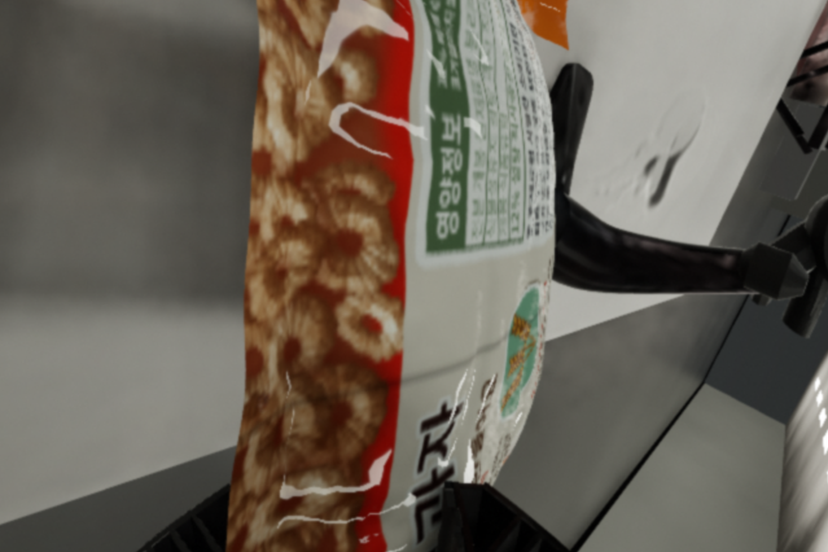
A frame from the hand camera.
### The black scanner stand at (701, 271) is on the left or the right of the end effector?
Right

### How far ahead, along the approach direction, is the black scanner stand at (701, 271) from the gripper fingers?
17.7 centimetres

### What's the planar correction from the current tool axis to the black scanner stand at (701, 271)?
17.1 centimetres to the right, then 6.3 centimetres down

